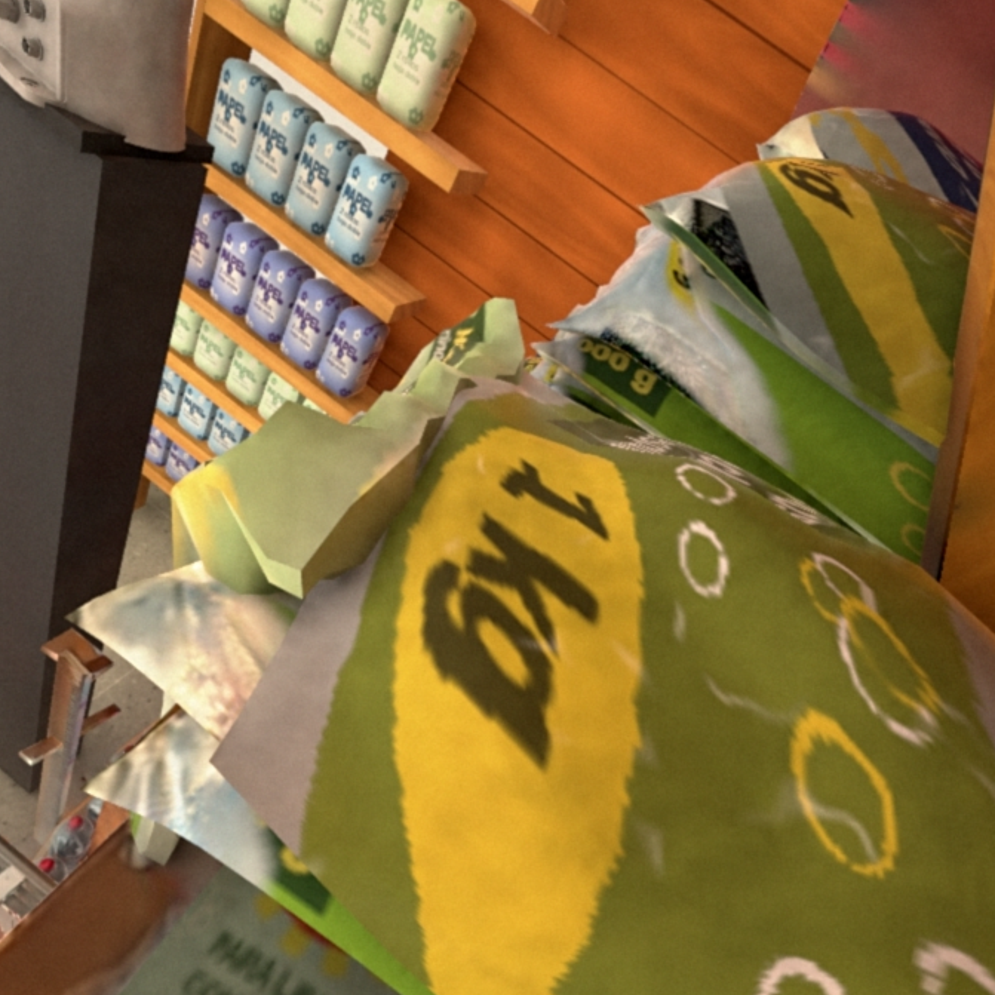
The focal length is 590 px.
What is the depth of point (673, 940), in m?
0.080
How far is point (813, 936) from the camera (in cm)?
8.0
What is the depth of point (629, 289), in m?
0.210
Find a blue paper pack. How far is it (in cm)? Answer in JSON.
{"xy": [356, 236], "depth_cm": 127.8}
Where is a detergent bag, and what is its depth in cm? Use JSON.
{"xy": [269, 496], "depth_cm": 9.8}
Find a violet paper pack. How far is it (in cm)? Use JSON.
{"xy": [233, 292], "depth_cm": 147.0}
